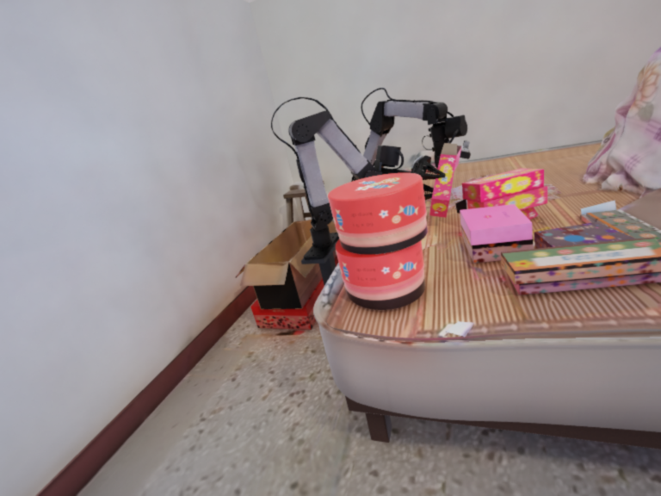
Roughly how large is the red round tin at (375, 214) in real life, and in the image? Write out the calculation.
Actual span ~ 18.8 cm
Opposite edges: (334, 222), (425, 206)
Span in the image = sqrt((425 - 334)**2 + (222 - 206)**2) = 92 px
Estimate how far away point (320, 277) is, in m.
1.57
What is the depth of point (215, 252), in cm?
152.4
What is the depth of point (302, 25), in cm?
188.4
